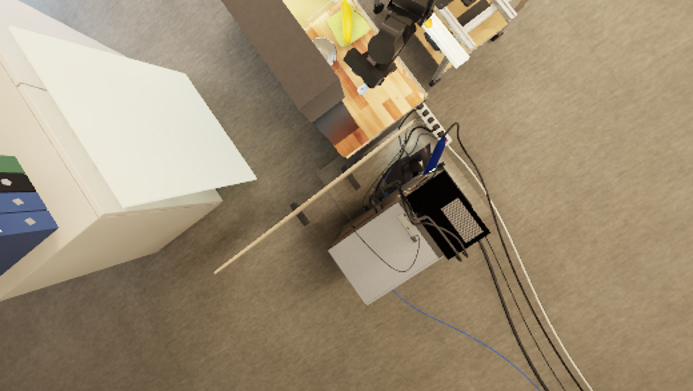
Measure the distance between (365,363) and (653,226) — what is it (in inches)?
52.48

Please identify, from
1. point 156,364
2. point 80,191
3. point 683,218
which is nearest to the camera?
point 80,191

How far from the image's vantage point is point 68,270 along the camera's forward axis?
3.110ft

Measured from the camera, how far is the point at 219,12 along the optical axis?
4.780 ft

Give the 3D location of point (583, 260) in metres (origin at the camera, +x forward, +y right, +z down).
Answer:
(1.379, 0.977, 0.272)

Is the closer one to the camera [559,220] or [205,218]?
[559,220]

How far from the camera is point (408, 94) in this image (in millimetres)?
893

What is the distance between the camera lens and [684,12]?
4.328 feet

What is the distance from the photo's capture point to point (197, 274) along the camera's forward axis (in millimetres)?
1512

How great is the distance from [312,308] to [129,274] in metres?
0.994

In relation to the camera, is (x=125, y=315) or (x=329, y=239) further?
(x=125, y=315)

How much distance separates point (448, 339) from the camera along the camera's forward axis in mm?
1431

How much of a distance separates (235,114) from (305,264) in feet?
2.676

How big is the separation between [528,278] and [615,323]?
1.238 feet

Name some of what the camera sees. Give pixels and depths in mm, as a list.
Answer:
- green towel (333, 23): 890 mm

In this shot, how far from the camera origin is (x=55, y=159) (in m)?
0.775

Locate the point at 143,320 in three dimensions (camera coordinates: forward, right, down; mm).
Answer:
(1544, -1084, 662)

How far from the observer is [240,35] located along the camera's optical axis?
1453 mm
